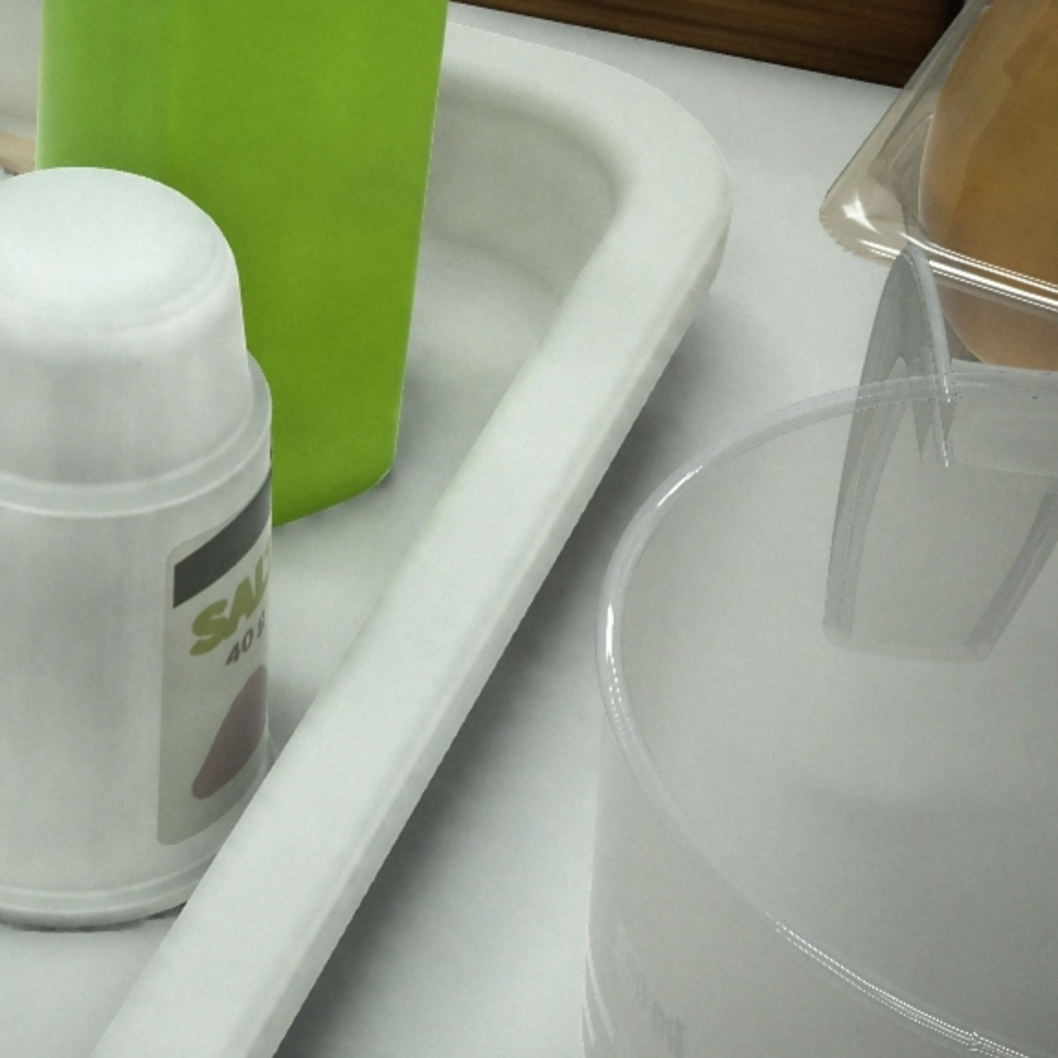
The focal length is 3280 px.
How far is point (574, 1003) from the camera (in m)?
0.34
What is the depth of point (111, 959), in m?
0.33
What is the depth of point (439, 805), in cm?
35.7
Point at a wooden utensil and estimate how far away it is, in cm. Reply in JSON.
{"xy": [4, 155], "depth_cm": 44.0}
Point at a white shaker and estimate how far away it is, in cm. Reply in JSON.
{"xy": [54, 781], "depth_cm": 32.2}
